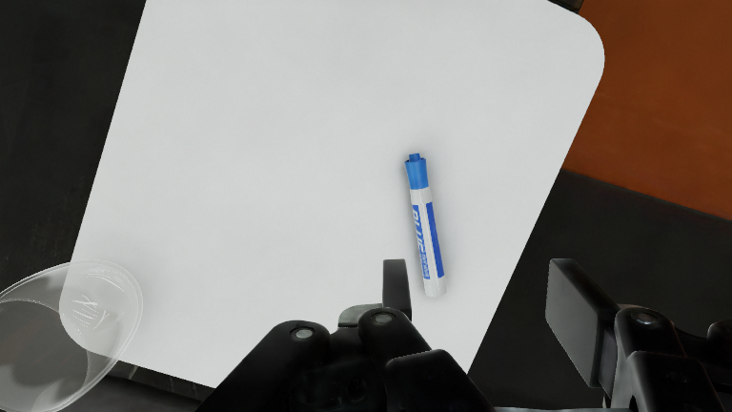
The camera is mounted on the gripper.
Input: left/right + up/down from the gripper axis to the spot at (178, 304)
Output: Left 8.0 in; down 5.3 in.
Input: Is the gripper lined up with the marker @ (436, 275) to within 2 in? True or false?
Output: False.
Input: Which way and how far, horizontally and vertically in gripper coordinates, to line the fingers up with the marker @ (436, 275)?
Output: Right 0.7 in; down 4.1 in.
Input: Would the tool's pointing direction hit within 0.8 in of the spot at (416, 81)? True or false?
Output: False.
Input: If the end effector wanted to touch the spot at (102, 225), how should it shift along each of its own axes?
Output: Left 10.3 in; down 2.5 in; forward 9.6 in.
